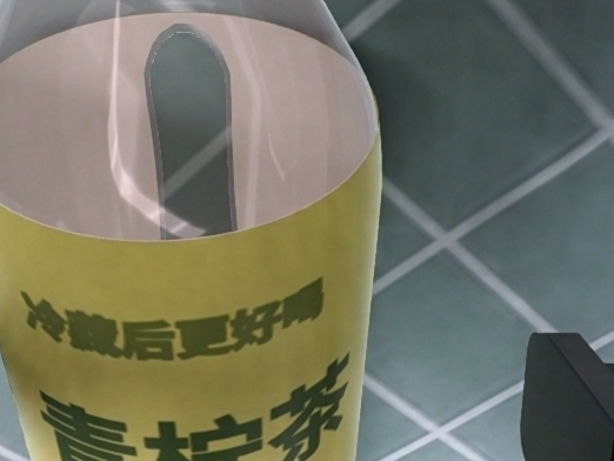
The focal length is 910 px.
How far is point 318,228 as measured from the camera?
0.369 feet

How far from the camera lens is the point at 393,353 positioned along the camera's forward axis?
7.96 inches

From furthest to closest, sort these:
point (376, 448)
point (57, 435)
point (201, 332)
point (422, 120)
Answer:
1. point (376, 448)
2. point (422, 120)
3. point (57, 435)
4. point (201, 332)

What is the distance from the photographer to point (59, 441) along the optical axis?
0.437 ft

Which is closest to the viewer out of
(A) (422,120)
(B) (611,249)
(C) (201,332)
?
(C) (201,332)

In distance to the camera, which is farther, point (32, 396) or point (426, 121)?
point (426, 121)

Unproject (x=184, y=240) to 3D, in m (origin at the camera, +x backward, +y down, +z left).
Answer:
(-0.104, 0.001, 0.014)

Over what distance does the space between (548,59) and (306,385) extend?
70 mm

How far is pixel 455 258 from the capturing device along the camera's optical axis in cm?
18.4

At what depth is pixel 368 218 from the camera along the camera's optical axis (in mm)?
123

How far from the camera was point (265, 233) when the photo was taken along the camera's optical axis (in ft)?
0.352

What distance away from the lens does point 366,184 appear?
0.119 metres

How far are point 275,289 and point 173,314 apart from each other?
13mm

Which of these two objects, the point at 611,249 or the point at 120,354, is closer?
the point at 120,354

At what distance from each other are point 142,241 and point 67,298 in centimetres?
1.4

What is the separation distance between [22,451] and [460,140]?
0.131 metres

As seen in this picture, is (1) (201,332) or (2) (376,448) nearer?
(1) (201,332)

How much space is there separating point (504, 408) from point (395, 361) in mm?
32

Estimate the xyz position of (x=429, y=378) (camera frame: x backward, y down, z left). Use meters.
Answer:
(-0.208, 0.034, -0.028)

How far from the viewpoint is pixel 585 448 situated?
0.118 meters

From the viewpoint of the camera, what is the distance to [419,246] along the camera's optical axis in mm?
182

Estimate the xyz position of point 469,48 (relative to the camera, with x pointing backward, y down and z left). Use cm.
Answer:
(-15.3, -3.1, -2.8)
